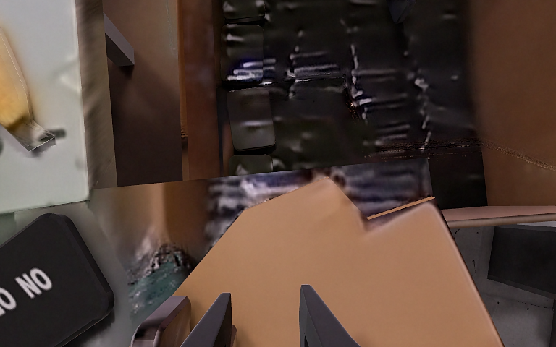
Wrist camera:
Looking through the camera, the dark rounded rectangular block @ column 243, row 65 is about 49.4 centimeters away.
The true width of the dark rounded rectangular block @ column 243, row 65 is 6.2 centimeters.
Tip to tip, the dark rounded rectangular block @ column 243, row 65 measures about 9.0 centimeters.
